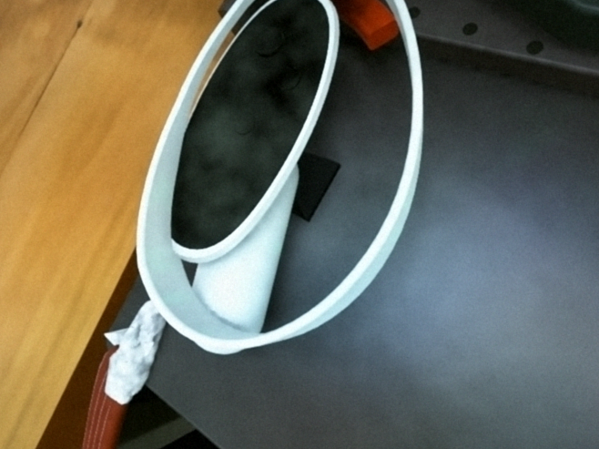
[request] Tell me how far into the scene the point at [270, 98] sits, measured from the camera. Answer in millimetres.
[reply] 132
[request] What's the camera depth reading for the controller at pixel [250, 189]? Answer in millimetres.
[reply] 127
[request] Range to the point at [231, 86]? Answer in millimetres.
[reply] 139
[request] what is distance of the point at [132, 126] to the camera
Answer in millimetres.
[reply] 233
[request] Say the depth of the point at [114, 168]. Answer in millimetres.
[reply] 230
[request] How long would a straight line from the point at [299, 195] to the controller at pixel [250, 189] be? Answer in millimetres.
[reply] 37
